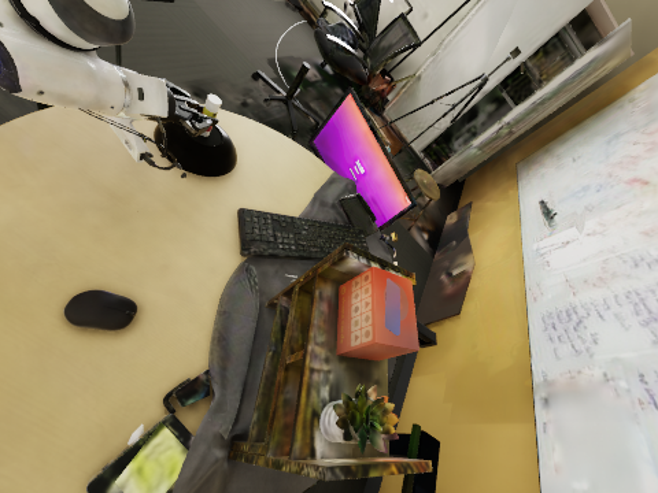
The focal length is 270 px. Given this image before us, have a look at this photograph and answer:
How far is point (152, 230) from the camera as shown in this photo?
2.215 ft

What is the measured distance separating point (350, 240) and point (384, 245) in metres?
0.20

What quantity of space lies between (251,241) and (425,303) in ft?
5.63

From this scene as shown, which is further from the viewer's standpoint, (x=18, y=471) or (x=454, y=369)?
(x=454, y=369)

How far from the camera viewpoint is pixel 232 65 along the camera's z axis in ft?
7.21

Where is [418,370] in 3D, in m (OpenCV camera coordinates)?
(0.576, 0.771, 1.637)

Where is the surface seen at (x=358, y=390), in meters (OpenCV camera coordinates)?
(0.046, 0.202, 0.381)

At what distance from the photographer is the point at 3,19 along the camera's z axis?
0.44m

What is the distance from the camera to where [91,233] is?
617 millimetres

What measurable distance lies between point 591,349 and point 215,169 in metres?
1.45

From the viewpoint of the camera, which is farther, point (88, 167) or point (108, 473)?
point (88, 167)

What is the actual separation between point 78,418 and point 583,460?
125.2 cm

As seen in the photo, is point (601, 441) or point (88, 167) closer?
point (88, 167)

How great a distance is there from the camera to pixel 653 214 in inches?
42.09

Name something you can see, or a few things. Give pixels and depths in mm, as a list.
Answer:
- potted plant (362, 416): 357 mm
- office chair (331, 39): 2015 mm
- black keyboard (292, 240): 826 mm
- red box (373, 311): 418 mm
- black computer mouse (93, 307): 543 mm

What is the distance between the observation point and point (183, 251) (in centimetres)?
68.7

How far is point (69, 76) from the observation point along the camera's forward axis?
472 mm

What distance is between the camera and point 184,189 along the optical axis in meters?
0.76
